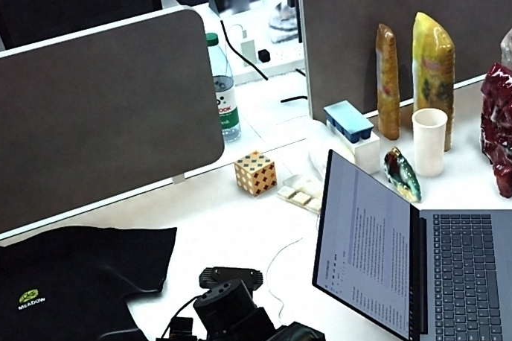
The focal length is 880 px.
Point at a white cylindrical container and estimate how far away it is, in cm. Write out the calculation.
Pixel: (429, 144)
Edges: (429, 108), (429, 177)
Apparent size = 177 - 108 = 69 px
True size: about 13.1 cm
Distance from the camera = focal length * true size / apparent size = 880 * 13.1 / 69 = 167.1 cm
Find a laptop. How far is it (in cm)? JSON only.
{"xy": [440, 274], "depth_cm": 149.8}
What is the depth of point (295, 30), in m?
2.16
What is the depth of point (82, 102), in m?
1.53
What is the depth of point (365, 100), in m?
1.85
